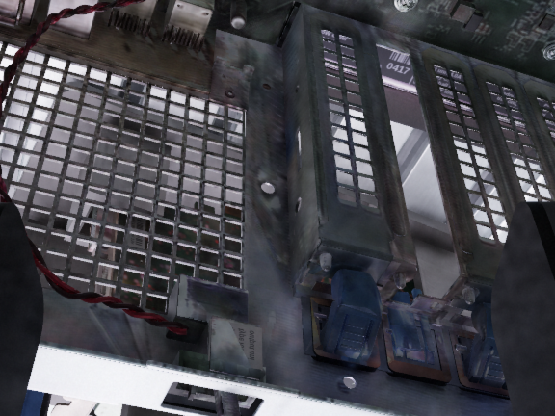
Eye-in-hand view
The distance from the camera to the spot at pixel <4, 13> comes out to 24.5 centimetres.
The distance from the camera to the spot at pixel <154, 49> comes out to 26.3 centimetres.
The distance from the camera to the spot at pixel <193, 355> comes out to 17.5 centimetres.
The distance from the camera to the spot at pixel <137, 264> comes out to 29.9 centimetres.
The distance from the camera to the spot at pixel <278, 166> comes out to 24.9 centimetres.
